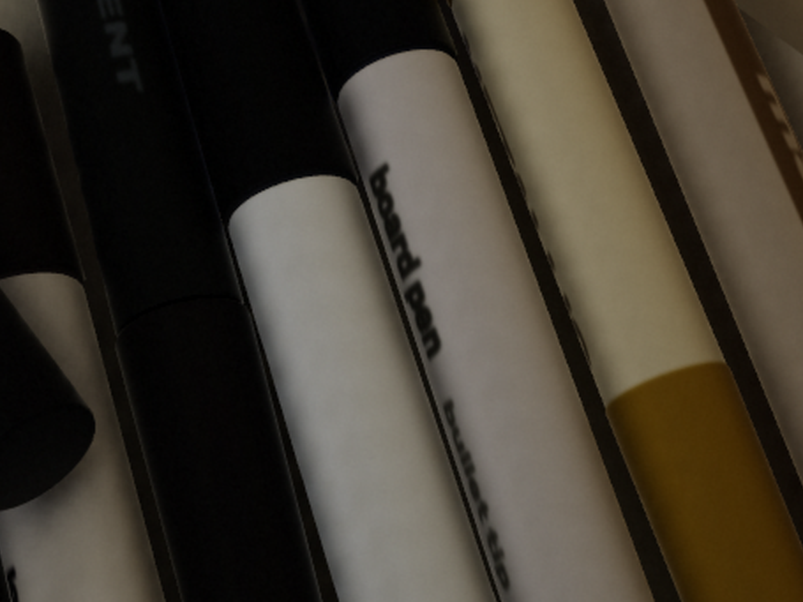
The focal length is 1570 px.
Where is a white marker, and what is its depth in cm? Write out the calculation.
Pixel: (359, 495)
Edges: (298, 463), (433, 418)
Span in the image = √((433 − 298)² + (463 − 418)²) = 142 px
Physical span ≈ 1.5 cm
Depth = focal length × physical span ÷ span in the image = 1570 × 1.5 ÷ 142 = 16.6 cm
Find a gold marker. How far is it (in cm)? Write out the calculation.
Pixel: (625, 237)
Edges: (586, 354), (702, 307)
Span in the image = √((702 − 586)² + (354 − 307)²) = 125 px
Physical span ≈ 1.4 cm
Depth = focal length × physical span ÷ span in the image = 1570 × 1.4 ÷ 125 = 17.6 cm
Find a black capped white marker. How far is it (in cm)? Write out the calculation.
Pixel: (442, 235)
Edges: (436, 401), (564, 354)
Span in the image = √((564 − 436)² + (401 − 354)²) = 136 px
Physical span ≈ 1.5 cm
Depth = focal length × physical span ÷ span in the image = 1570 × 1.5 ÷ 136 = 17.3 cm
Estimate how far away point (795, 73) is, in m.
0.19
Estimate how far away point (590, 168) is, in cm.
17.4
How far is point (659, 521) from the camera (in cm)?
16.4
